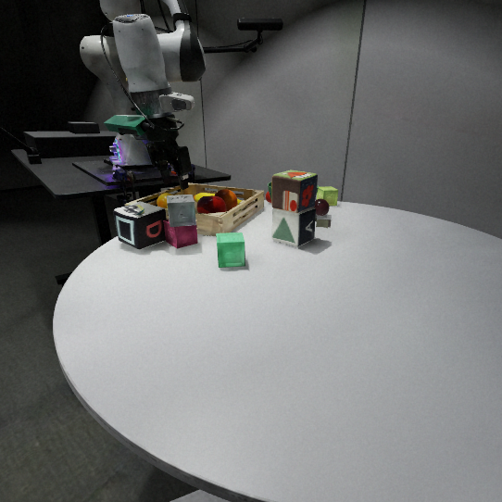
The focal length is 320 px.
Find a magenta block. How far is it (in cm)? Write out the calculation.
Position in the image: (187, 235)
Edges: (164, 234), (197, 232)
Span in pixels = sqrt((197 - 164)^2 + (234 - 232)^2) = 33 px
Physical span: about 7.6 cm
Depth = focal length * physical span / span in pixels = 320 * 7.6 / 33 = 73.7 cm
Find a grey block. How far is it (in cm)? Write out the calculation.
Position in the image: (184, 204)
Edges: (180, 195), (182, 225)
Span in pixels = sqrt((182 - 180)^2 + (225 - 195)^2) = 30 px
Physical span: about 6.7 cm
Depth = focal length * physical span / span in pixels = 320 * 6.7 / 30 = 71.5 cm
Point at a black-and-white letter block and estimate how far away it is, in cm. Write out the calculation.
Position in the image: (142, 234)
Edges: (116, 230), (162, 221)
Span in pixels = sqrt((162 - 116)^2 + (230 - 221)^2) = 47 px
Physical span: about 10.0 cm
Depth = focal length * physical span / span in pixels = 320 * 10.0 / 47 = 68.1 cm
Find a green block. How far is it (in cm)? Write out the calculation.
Position in the image: (227, 250)
Edges: (216, 250), (245, 249)
Span in pixels = sqrt((245 - 216)^2 + (250 - 249)^2) = 29 px
Physical span: about 5.5 cm
Depth = focal length * physical span / span in pixels = 320 * 5.5 / 29 = 60.7 cm
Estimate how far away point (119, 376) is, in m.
0.37
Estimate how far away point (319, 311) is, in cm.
50.3
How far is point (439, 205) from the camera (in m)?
1.55
